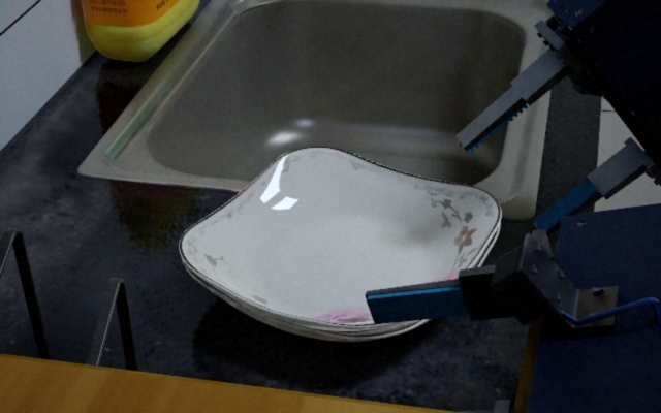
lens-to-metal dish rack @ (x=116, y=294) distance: 55.4 cm
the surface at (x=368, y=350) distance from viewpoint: 71.1 cm
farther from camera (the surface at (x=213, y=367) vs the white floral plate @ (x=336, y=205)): the white floral plate @ (x=336, y=205)
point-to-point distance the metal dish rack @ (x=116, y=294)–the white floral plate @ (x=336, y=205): 29.3 cm
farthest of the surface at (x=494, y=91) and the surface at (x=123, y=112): the surface at (x=494, y=91)
